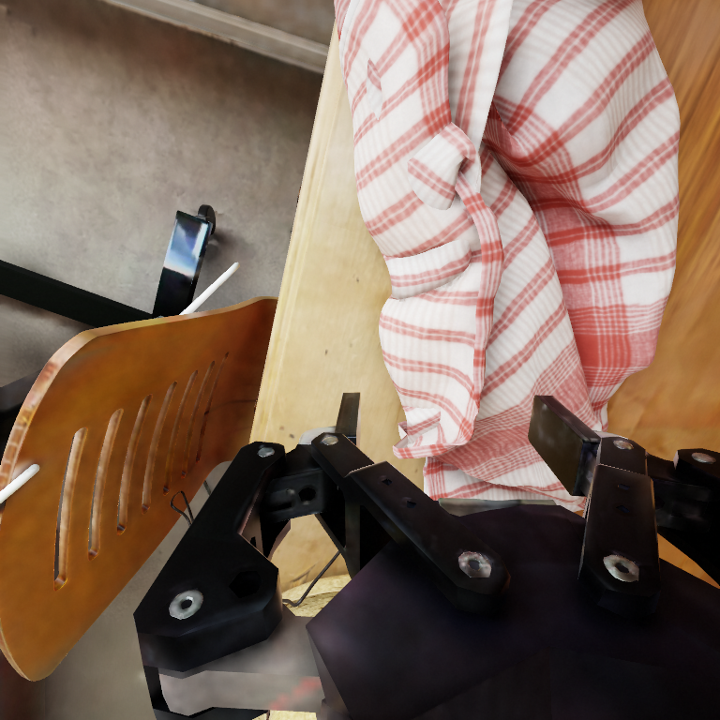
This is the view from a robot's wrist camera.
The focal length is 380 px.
- What is the spot at (589, 121)'s position relative to the fingertips, in the tool frame?
1. 8 cm left, then 13 cm up, then 8 cm forward 2. 8 cm left, then 13 cm down, then 8 cm forward 3. 8 cm right, then 13 cm up, then 8 cm forward 4. 8 cm right, then 13 cm down, then 8 cm forward
- 3.
- Tell me the distance from the viewpoint to the spot at (511, 44).
1. 21 cm 2. 5 cm 3. 10 cm 4. 43 cm
- 1.
- am i left of the spot at (511, 44)
1. Yes 2. No
- 1.
- Lateral shift needed to align the end effector with the spot at (652, 43)?
1. 12 cm left 2. 12 cm right
- 2.
